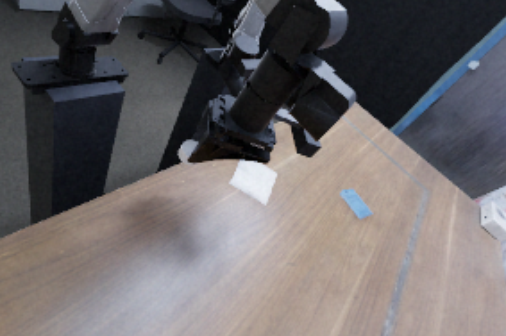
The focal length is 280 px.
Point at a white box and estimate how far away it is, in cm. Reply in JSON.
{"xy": [499, 229], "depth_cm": 90.3}
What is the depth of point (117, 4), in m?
0.447
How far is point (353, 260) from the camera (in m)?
0.578
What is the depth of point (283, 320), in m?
0.428
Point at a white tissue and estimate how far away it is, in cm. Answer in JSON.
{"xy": [247, 174], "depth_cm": 61.1}
